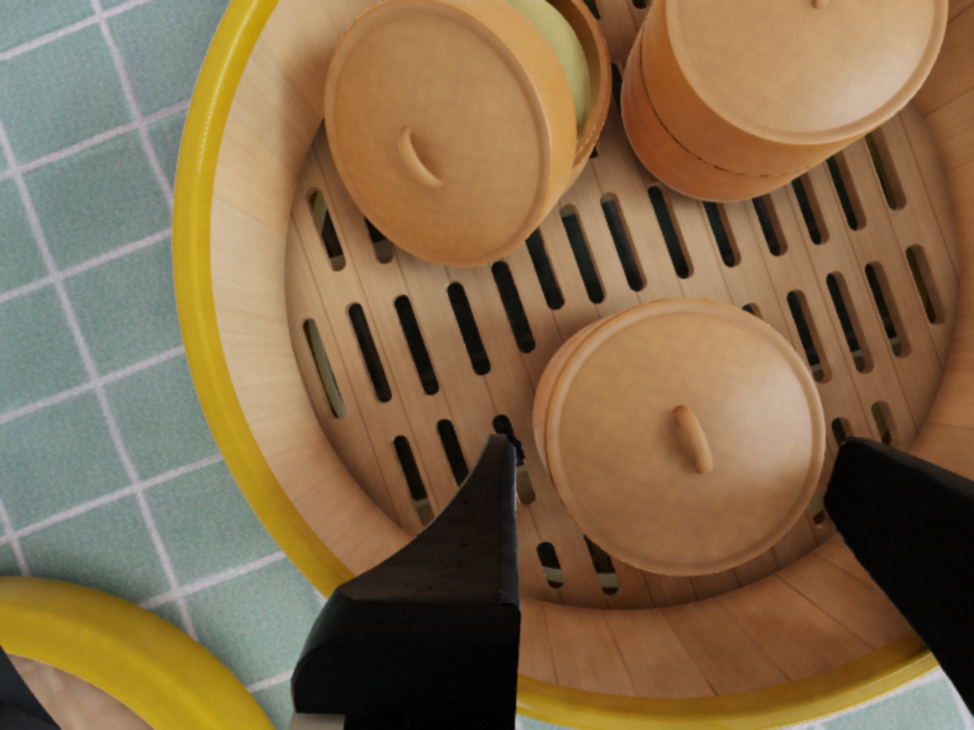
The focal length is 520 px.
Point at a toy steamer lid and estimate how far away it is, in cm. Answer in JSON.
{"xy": [634, 415], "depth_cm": 11.0}
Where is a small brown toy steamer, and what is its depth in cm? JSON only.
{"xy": [658, 161], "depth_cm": 14.4}
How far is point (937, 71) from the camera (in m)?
0.145
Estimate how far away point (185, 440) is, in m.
0.179
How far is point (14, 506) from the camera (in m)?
0.180
